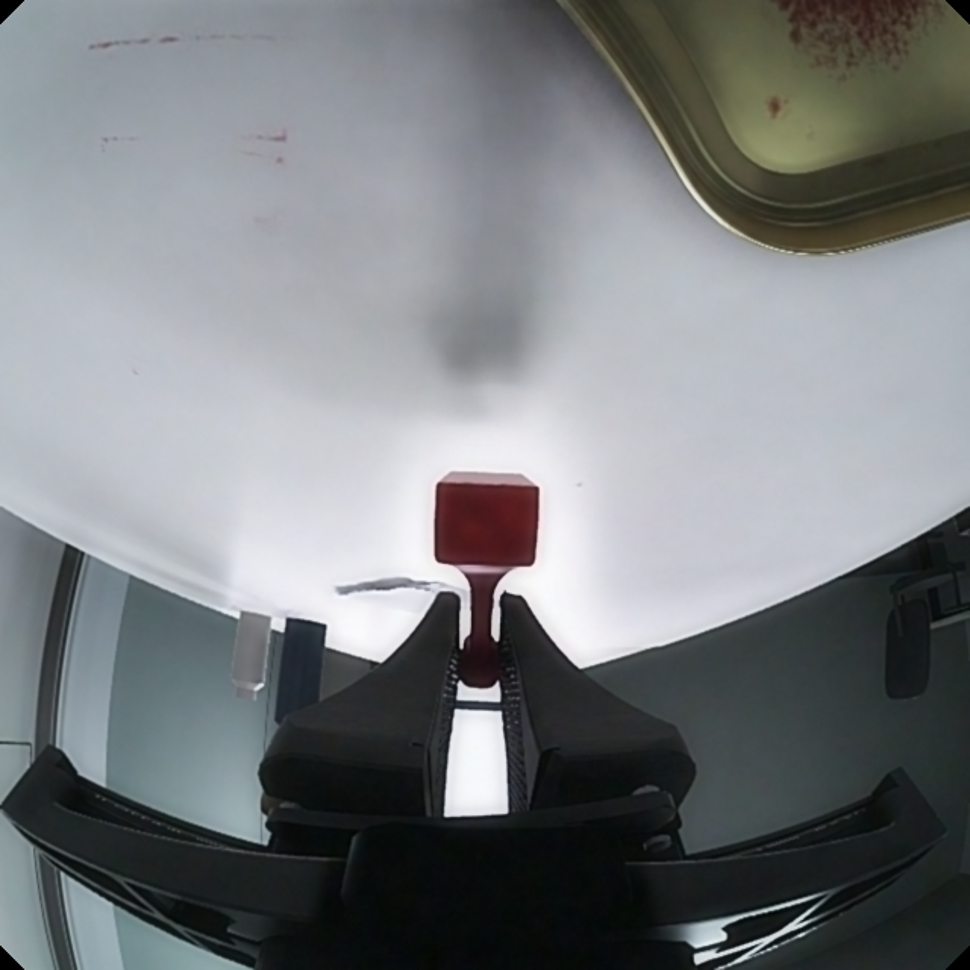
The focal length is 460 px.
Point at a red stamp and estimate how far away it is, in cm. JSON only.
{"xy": [502, 506], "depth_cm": 9.1}
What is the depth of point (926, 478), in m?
0.144
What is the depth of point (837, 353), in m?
0.091
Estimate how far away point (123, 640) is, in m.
0.915
